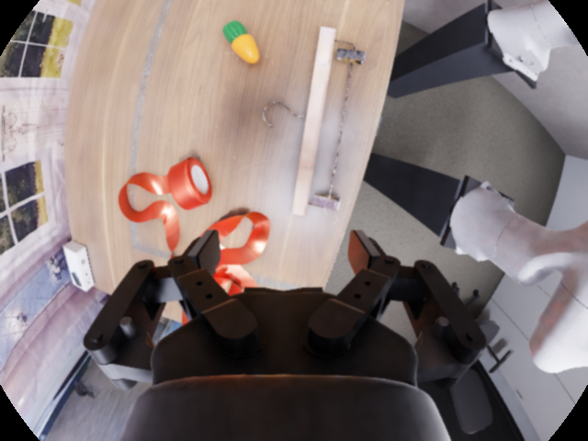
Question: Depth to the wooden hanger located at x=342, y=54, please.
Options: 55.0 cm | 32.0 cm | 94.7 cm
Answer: 32.0 cm

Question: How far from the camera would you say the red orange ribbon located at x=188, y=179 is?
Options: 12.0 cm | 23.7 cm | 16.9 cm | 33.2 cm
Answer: 33.2 cm

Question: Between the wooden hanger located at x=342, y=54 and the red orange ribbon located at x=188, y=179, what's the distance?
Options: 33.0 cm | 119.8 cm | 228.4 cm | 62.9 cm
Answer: 33.0 cm

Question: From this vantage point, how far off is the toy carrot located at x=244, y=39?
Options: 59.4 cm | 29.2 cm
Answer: 29.2 cm

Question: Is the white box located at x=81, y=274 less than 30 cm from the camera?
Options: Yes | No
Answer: No

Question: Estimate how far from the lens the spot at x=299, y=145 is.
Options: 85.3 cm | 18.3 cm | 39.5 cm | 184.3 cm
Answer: 39.5 cm

